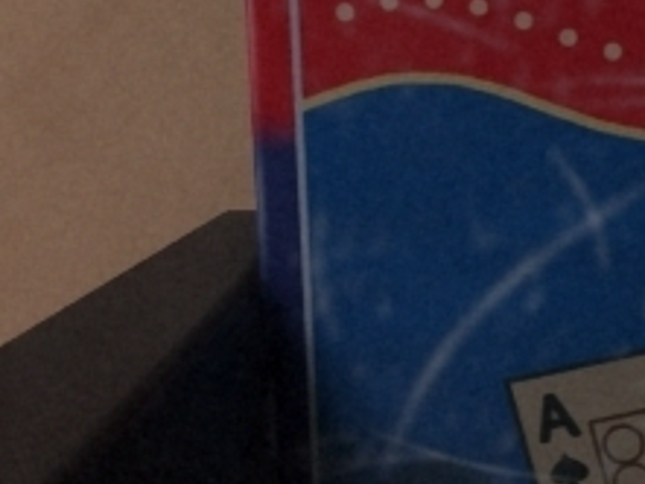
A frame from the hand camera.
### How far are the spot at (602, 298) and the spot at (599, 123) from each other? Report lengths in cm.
Around 1.0 centimeters

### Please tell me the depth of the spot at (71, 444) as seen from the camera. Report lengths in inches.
Around 3.0 inches

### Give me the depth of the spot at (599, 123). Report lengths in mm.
Around 93 millimeters

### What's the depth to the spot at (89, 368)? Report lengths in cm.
Around 8.5 centimeters

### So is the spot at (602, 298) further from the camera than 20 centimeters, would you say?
No

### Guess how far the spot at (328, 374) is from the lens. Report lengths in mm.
Around 101 millimeters

